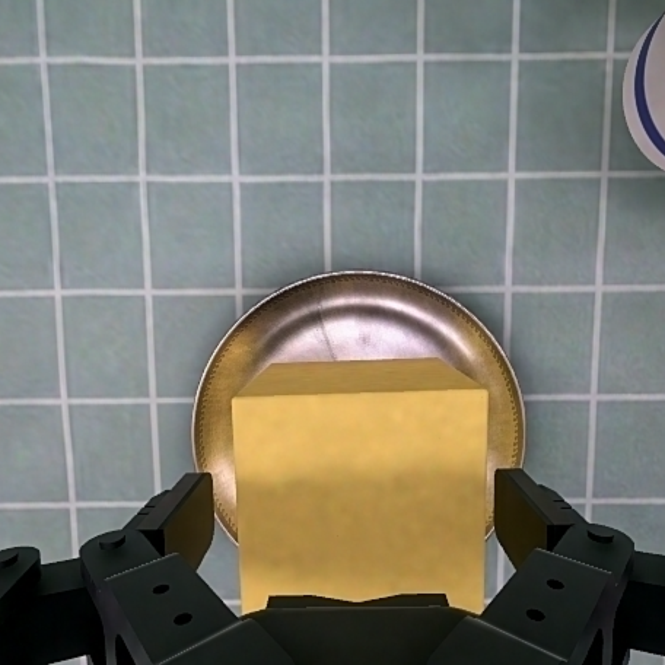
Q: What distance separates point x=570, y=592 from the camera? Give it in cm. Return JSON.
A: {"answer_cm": 6.9}
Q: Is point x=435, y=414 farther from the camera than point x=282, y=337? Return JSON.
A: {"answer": false}
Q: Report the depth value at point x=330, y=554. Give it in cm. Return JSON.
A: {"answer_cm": 13.6}
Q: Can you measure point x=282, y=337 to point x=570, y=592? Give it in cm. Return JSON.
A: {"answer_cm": 14.8}
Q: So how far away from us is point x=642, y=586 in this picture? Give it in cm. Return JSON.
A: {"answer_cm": 8.7}
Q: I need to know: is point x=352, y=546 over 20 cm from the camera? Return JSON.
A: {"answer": false}
